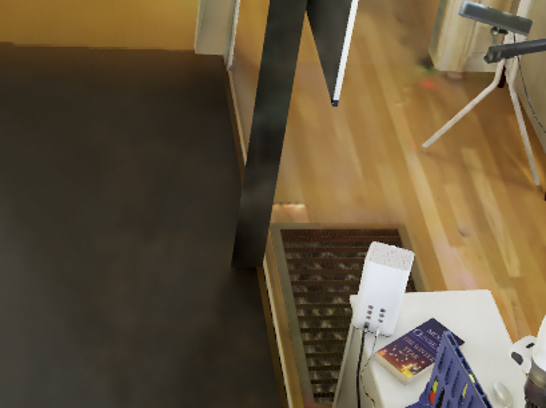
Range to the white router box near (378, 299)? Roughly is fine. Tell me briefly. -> Measured from the camera, the white router box near (378, 299) is 2.9 metres away.
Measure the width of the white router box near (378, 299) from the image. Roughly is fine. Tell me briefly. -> The span of the white router box near (378, 299) from edge to edge is 0.1 metres.
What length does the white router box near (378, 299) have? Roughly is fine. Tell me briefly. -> The estimate for the length of the white router box near (378, 299) is 0.2 metres.
